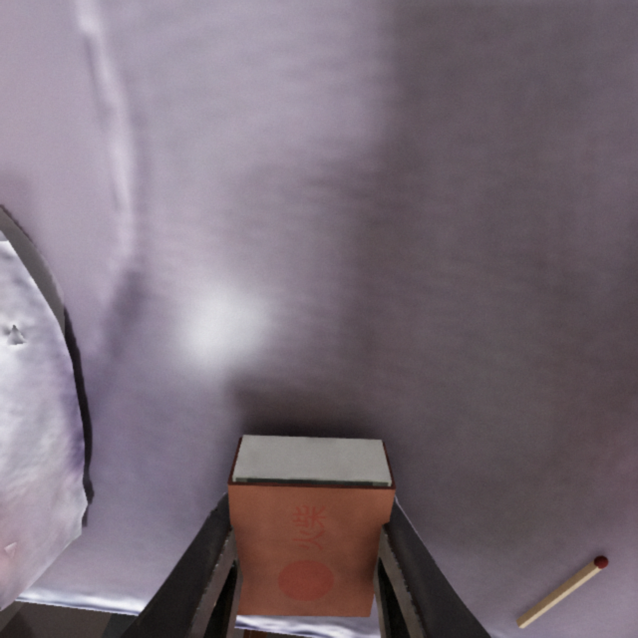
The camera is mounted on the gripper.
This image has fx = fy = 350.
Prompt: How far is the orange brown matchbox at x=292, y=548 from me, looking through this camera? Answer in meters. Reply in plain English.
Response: Its depth is about 0.080 meters.

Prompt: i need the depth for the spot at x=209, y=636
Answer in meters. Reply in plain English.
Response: Approximately 0.073 meters.

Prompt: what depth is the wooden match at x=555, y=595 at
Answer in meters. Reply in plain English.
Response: The camera is 0.118 meters from the wooden match at x=555, y=595.

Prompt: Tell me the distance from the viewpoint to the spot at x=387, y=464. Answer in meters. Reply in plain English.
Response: That's 0.077 meters.

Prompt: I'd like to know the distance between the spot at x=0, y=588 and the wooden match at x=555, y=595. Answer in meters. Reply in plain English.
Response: ~0.160 meters

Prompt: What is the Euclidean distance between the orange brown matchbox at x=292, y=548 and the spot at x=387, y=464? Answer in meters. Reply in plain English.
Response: 0.030 meters or so.

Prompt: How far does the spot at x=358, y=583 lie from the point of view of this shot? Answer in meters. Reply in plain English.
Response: It's 0.086 meters away.

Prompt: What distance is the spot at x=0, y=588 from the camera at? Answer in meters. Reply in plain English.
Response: Estimated at 0.079 meters.

